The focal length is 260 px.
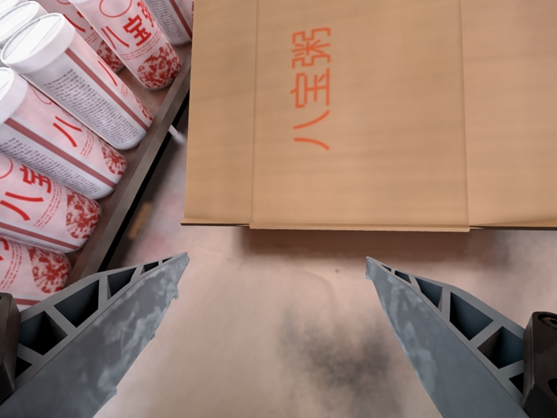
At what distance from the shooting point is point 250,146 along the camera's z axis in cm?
20.3

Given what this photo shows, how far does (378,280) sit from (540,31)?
189 mm

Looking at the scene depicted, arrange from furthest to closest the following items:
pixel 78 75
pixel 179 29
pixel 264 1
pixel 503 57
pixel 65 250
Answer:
pixel 179 29 > pixel 65 250 > pixel 78 75 > pixel 264 1 > pixel 503 57

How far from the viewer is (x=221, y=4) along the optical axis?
0.225 meters

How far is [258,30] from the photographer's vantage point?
210mm

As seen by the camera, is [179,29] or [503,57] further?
[179,29]

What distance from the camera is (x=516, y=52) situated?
160 mm

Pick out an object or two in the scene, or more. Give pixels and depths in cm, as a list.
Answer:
- white lidded pink can (119, 5): 28.2 cm

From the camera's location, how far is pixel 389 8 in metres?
0.182

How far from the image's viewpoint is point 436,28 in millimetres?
172

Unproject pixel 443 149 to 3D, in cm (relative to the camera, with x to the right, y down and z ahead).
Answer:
(10.4, -3.8, 16.4)

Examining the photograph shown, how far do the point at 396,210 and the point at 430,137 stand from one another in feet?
0.169

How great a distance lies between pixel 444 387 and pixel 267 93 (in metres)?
0.199

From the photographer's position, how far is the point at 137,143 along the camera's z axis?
323mm

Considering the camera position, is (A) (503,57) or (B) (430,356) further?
(A) (503,57)

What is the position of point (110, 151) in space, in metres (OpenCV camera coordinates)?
(-0.186, -0.063, 0.294)

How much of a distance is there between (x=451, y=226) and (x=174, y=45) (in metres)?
0.445

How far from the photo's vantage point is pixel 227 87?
8.46 inches
